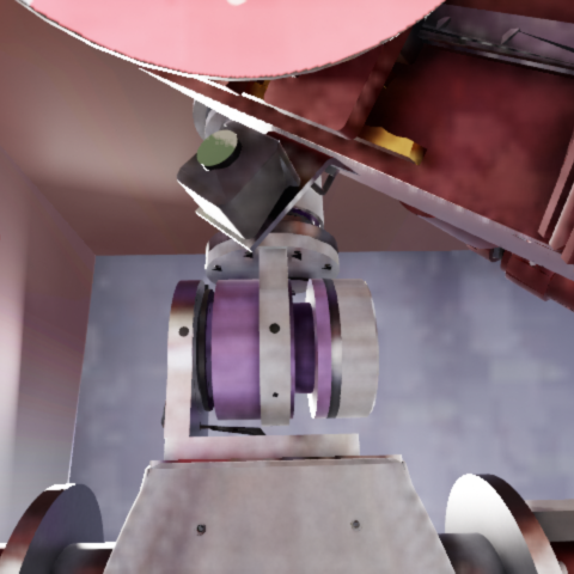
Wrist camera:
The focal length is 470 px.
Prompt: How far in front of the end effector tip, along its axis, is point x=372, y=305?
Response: 8.2 in

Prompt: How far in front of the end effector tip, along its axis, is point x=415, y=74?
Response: 1.7 in

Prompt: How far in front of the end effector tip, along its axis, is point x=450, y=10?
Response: 1.6 in

